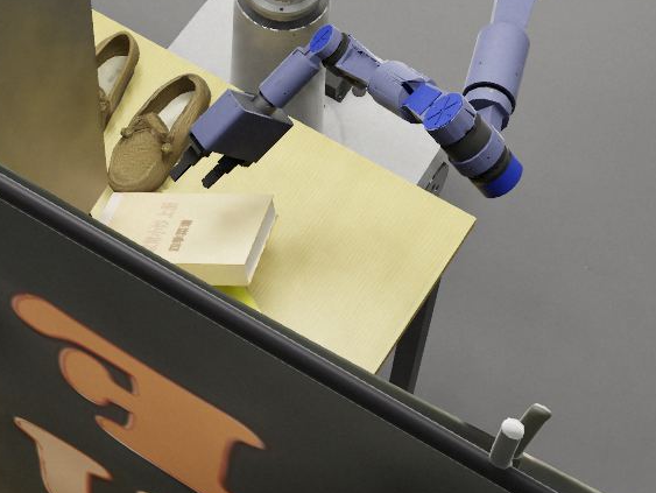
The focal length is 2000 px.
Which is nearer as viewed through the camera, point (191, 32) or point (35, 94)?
point (35, 94)

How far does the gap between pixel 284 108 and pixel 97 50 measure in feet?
1.300

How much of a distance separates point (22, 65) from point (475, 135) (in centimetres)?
58.2

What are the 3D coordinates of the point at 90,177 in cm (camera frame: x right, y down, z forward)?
(-35.3, -10.2, 298.2)

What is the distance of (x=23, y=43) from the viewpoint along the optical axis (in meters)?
2.473

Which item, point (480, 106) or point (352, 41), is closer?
point (480, 106)

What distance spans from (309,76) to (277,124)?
0.322ft

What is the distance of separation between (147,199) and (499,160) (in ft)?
2.412

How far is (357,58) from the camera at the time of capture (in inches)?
111.71

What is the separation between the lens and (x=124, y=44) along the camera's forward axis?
10.809 ft

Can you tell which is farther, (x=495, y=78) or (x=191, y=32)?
(x=191, y=32)

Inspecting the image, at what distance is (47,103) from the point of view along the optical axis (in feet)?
8.703

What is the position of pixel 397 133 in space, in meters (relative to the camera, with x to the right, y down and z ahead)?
(0.132, -0.213, 3.772)

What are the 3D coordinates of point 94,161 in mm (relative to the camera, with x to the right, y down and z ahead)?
(-345, -126, 2966)

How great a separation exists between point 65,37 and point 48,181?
0.274 metres

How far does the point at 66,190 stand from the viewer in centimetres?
290.4

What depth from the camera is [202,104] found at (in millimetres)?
3217

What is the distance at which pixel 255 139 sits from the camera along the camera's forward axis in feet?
9.596

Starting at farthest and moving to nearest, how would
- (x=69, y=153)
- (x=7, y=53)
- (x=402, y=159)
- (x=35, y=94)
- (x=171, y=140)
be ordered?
1. (x=402, y=159)
2. (x=171, y=140)
3. (x=69, y=153)
4. (x=35, y=94)
5. (x=7, y=53)

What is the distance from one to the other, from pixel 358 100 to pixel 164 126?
0.693m

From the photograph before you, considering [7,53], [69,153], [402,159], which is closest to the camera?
[7,53]

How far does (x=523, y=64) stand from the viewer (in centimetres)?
271.0

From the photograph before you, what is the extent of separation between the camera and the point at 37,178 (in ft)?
9.050
